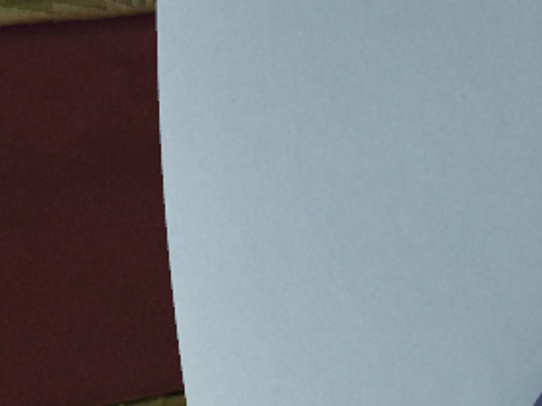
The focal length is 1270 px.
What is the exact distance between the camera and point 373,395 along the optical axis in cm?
42.4

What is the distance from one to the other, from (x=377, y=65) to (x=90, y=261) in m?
0.710

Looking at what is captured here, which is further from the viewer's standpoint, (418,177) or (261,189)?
(261,189)

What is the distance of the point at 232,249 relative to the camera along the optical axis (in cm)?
53.0

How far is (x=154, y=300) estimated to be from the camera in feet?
3.527

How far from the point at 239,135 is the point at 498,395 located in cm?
18.6

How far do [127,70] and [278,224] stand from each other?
1.993 feet

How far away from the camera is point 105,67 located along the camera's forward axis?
106.0 cm

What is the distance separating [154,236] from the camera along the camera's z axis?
3.486 ft

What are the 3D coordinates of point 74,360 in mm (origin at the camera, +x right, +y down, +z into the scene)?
(-163, 132, 1086)

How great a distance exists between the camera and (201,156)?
0.544 m

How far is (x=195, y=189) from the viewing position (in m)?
0.560

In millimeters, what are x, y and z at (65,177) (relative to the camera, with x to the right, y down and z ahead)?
(-164, -20, 1049)

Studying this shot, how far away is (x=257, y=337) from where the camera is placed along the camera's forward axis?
0.522 meters

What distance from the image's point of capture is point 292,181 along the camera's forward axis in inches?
17.94

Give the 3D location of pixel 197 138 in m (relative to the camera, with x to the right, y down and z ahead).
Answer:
(-0.031, -0.027, 0.545)

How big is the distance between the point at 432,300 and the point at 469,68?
0.253ft

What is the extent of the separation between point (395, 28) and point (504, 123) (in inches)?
2.30
